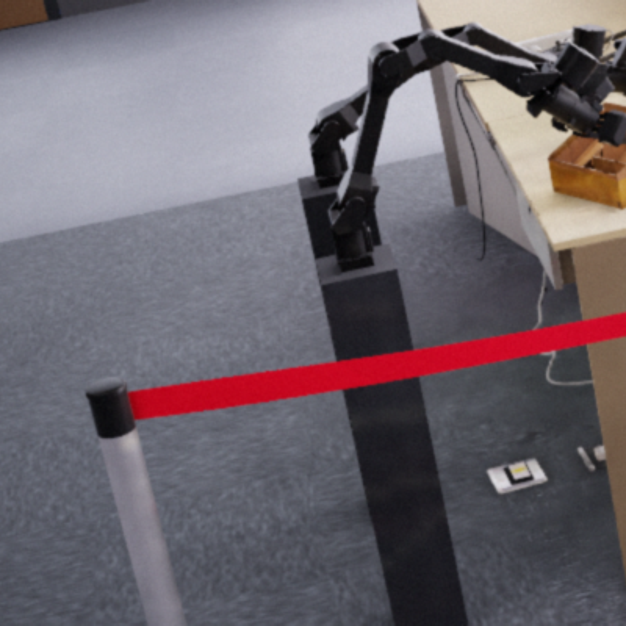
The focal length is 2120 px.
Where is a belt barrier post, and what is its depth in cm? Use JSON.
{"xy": [118, 420], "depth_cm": 321.4}
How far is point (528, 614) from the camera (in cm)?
411.5
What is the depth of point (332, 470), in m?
4.83
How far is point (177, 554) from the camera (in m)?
4.58
